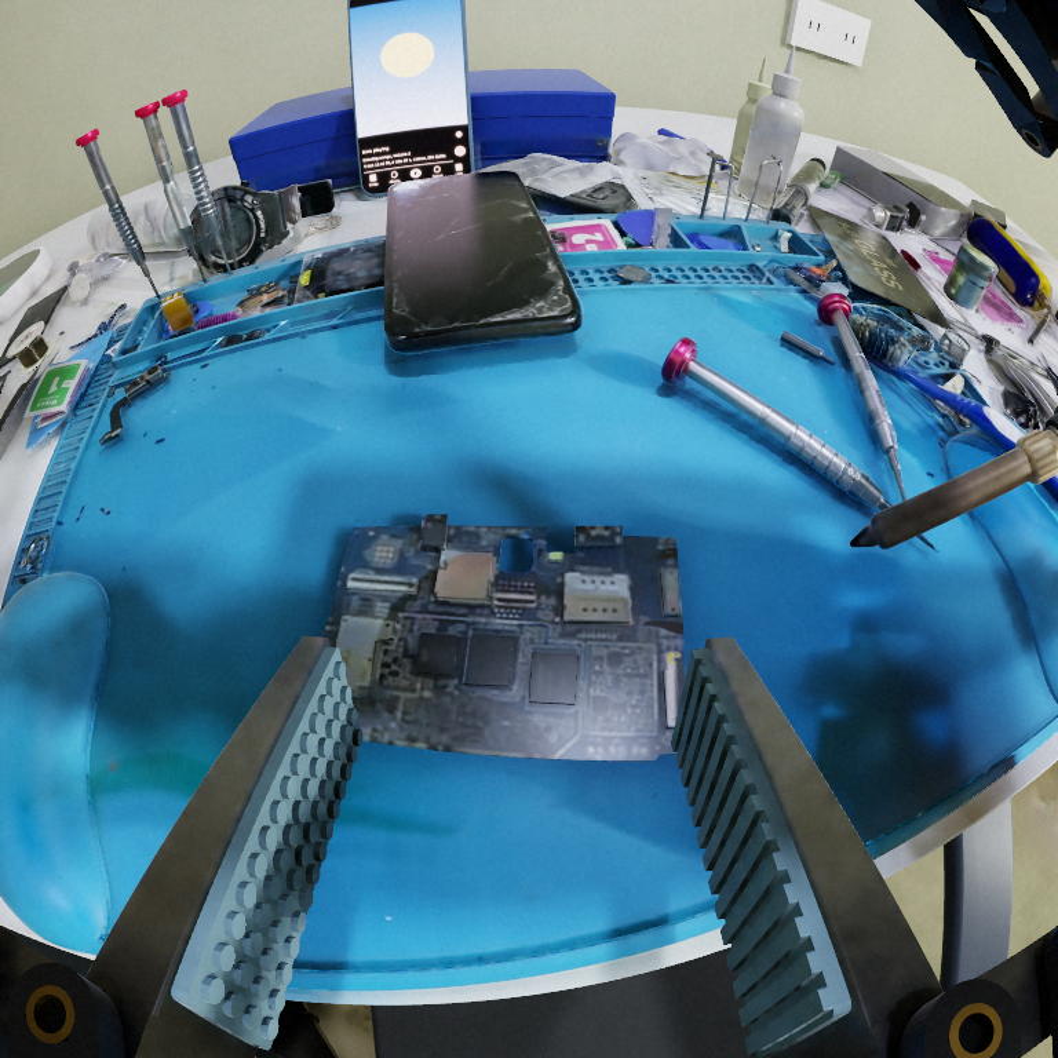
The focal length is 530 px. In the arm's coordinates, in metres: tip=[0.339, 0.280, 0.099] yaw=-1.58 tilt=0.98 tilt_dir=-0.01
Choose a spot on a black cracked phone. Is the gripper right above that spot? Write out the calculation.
Black cracked phone: pixel (455, 251)
Going straight down, the gripper lands at: (520, 729)
Gap right in the image ≈ -0.029 m
Gap up in the image ≈ 0.188 m
Image right, in the arm's axes = (cos(yaw), sin(yaw)) = (cos(-1.58), sin(-1.58)) = (-0.009, -1.000)
Image up, in the arm's axes = (-sin(yaw), cos(yaw)) = (1.000, -0.009)
Move = gap right × image right + gap up × image up = -0.029 × (-0.009, -1.000) + 0.188 × (1.000, -0.009) = (0.188, 0.027) m
Target = tip + move = (0.339, 0.280) + (0.188, 0.027) = (0.527, 0.307) m
Length of the move = √(0.188² + 0.027²) = 0.190 m
Lined up (within 0.02 m)? 0.190 ≥ 0.02, so no
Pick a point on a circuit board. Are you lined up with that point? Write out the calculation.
Circuit board: pixel (561, 653)
Going straight down, the gripper lands at: (520, 729)
Gap right in the image ≈ 0.011 m
Gap up in the image ≈ 0.019 m
Image right, in the arm's axes = (cos(yaw), sin(yaw)) = (cos(-1.58), sin(-1.58)) = (-0.009, -1.000)
Image up, in the arm's axes = (-sin(yaw), cos(yaw)) = (1.000, -0.009)
Move = gap right × image right + gap up × image up = 0.011 × (-0.009, -1.000) + 0.019 × (1.000, -0.009) = (0.019, -0.011) m
Target = tip + move = (0.339, 0.280) + (0.019, -0.011) = (0.358, 0.269) m
Length of the move = √(0.019² + (-0.011)²) = 0.022 m
Lined up (within 0.02 m)? 0.022 ≥ 0.02, so no
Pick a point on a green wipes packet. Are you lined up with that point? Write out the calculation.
Green wipes packet: pixel (65, 386)
Going straight down, the gripper lands at: (520, 729)
Gap right in the image ≈ -0.229 m
Gap up in the image ≈ 0.137 m
Image right, in the arm's axes = (cos(yaw), sin(yaw)) = (cos(-1.58), sin(-1.58)) = (-0.009, -1.000)
Image up, in the arm's axes = (-sin(yaw), cos(yaw)) = (1.000, -0.009)
Move = gap right × image right + gap up × image up = -0.229 × (-0.009, -1.000) + 0.137 × (1.000, -0.009) = (0.139, 0.228) m
Target = tip + move = (0.339, 0.280) + (0.139, 0.228) = (0.478, 0.508) m
Length of the move = √(0.139² + 0.228²) = 0.267 m
Lined up (within 0.02 m)? 0.267 ≥ 0.02, so no
